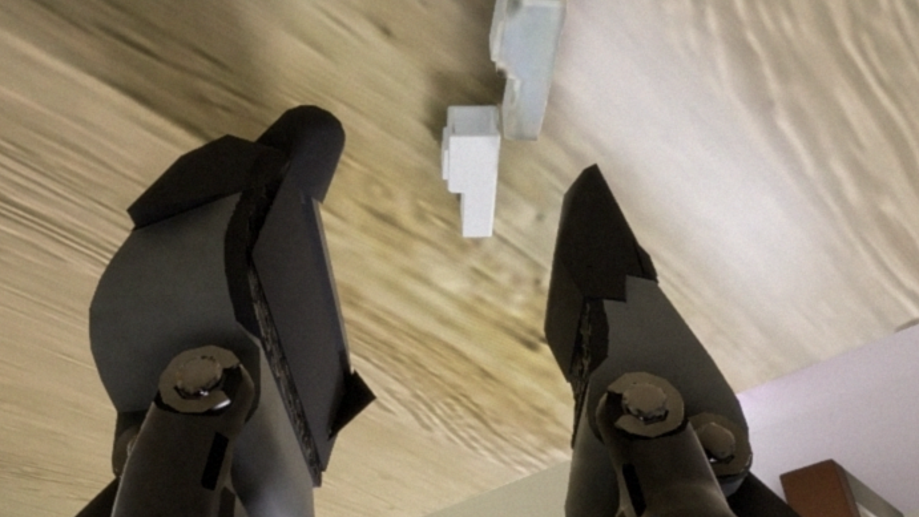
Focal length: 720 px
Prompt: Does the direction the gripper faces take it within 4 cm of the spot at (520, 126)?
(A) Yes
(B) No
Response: A

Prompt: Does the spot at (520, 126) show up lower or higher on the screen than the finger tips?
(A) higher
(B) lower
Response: A

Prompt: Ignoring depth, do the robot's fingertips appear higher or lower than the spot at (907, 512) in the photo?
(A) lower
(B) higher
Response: B

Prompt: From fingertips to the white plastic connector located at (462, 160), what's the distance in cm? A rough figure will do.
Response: 1 cm

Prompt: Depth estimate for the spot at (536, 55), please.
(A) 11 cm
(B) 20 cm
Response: A

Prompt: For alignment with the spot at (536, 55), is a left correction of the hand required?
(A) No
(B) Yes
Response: A

